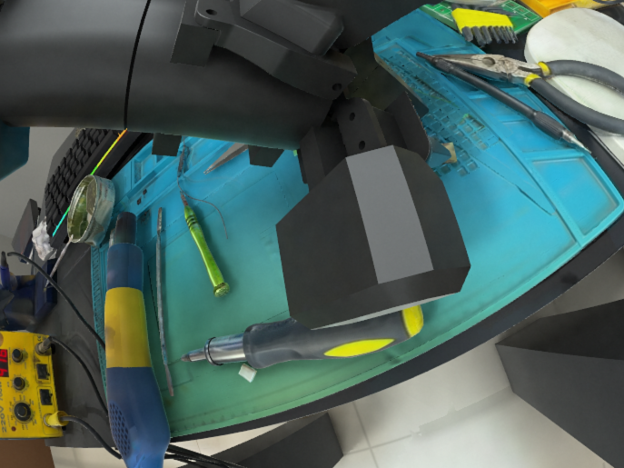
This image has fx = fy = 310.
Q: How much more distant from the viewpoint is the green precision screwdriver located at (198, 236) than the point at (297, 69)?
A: 14.8cm.
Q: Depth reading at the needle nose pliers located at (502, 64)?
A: 16.3cm.
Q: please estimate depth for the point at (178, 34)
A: 6.1cm.
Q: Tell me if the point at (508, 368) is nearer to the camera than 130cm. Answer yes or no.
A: Yes.
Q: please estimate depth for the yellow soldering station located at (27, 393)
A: 22.1cm.
